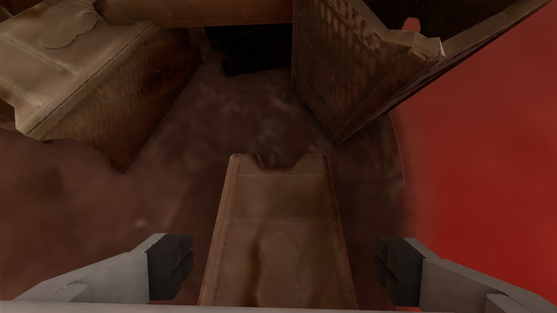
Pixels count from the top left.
Q1. How much distance separates the camera from the surface at (278, 191)?
A1. 12.1 cm

Q2. How far back is the surface at (182, 108) relative to the surface at (479, 128), as seen by the camera?
A2. 6.7 cm

Q3. Estimate the camera's range to the surface at (247, 273).
A3. 10.3 cm

Q4. How far off is the surface at (483, 174) from whoever took this picture?
A4. 12.8 cm

Q5. Of the two, the surface at (500, 53) and the surface at (388, 132), which is closest to the camera?
A5. the surface at (500, 53)

Q6. Between the surface at (500, 53) and the surface at (483, 174), how far is it?
A6. 7.0 cm

